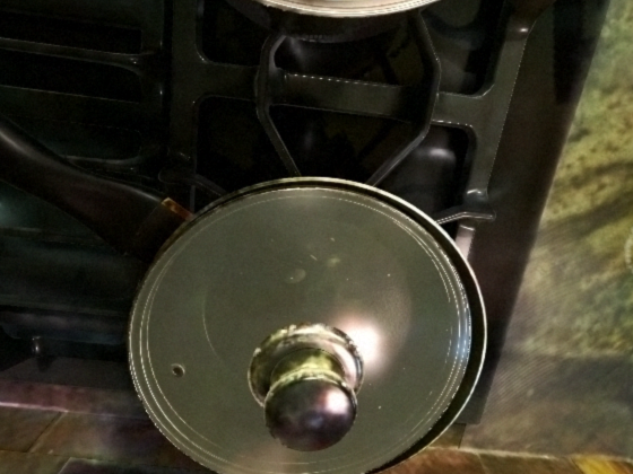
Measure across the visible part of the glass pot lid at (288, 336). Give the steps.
Actual span ~ 18.9 cm
Edge pixels: (126, 336), (471, 336)
Span in pixels = 471 - 126 = 345 px
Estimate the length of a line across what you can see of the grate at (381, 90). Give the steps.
Actual span ~ 22.6 cm
Edge pixels: (170, 85), (511, 94)
Span in pixels = sqrt((511 - 170)**2 + (94 - 85)**2) = 341 px
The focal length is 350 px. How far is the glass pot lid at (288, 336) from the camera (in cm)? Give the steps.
Depth = focal length * actual span / span in pixels = 350 * 18.9 / 345 = 19.2 cm
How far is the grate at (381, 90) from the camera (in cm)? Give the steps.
Depth = focal length * actual span / span in pixels = 350 * 22.6 / 341 = 23.2 cm
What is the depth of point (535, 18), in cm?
21.6
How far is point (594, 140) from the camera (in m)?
0.270
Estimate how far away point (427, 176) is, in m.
0.275
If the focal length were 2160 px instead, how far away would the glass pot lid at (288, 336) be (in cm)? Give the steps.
Depth = focal length * actual span / span in pixels = 2160 * 18.9 / 345 = 118.3 cm
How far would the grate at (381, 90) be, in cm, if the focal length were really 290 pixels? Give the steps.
Depth = focal length * actual span / span in pixels = 290 * 22.6 / 341 = 19.2 cm
